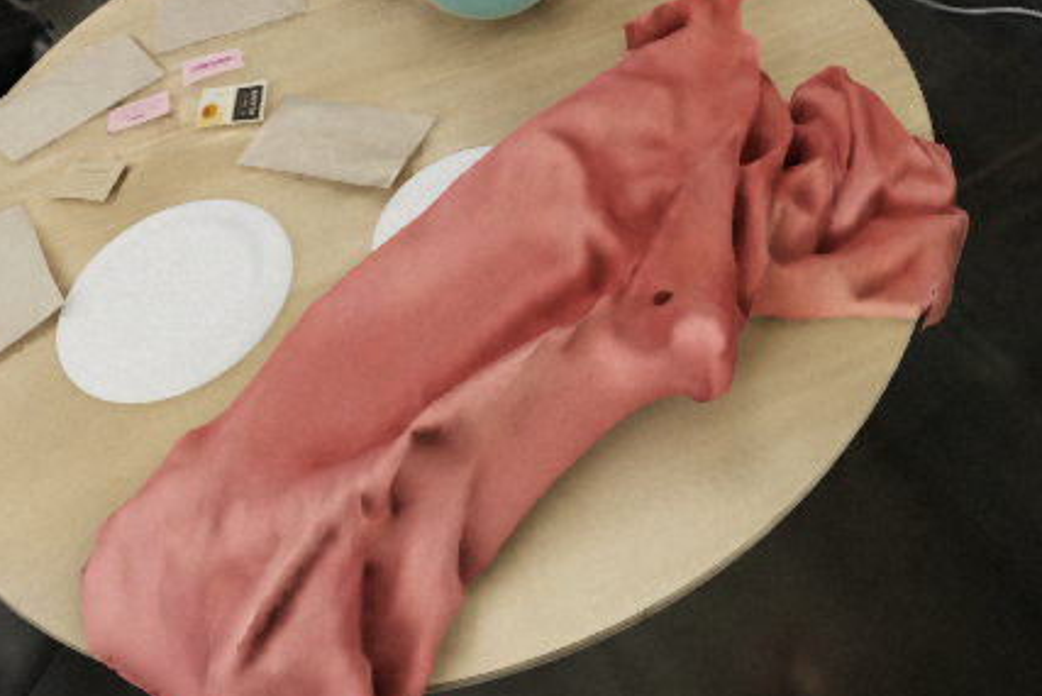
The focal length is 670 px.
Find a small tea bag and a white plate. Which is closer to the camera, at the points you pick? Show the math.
Small tea bag: pixel (233, 103), depth ≈ 65.6 cm
White plate: pixel (189, 274), depth ≈ 54.0 cm
Compare the depths: 54.0 < 65.6
Closer to the camera: white plate
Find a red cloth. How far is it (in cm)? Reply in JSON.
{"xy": [579, 291], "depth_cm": 44.4}
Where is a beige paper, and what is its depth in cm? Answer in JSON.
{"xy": [1, 269], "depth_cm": 57.1}
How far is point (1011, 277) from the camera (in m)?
1.281
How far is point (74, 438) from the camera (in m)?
0.483
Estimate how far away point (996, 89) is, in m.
1.541
